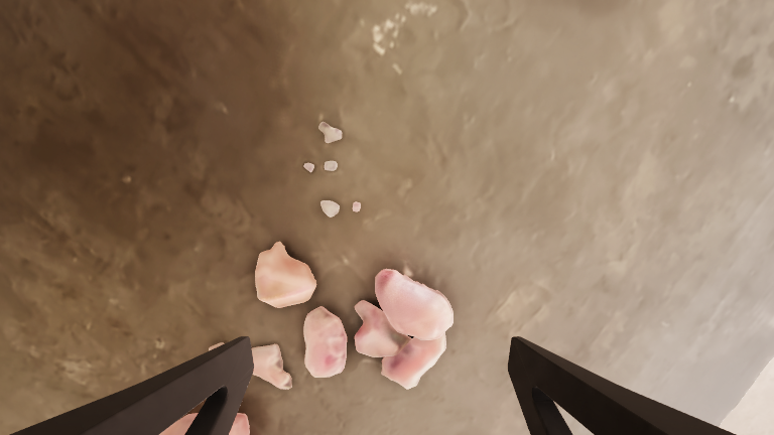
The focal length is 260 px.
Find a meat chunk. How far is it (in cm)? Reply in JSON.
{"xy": [408, 373], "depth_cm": 19.8}
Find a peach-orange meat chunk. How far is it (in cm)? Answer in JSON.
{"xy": [284, 284], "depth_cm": 18.2}
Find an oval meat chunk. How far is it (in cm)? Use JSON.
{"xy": [325, 335], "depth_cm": 18.7}
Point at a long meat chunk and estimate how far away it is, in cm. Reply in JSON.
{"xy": [422, 304], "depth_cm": 17.4}
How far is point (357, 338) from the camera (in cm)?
20.1
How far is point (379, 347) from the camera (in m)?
0.200
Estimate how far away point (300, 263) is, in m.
0.191
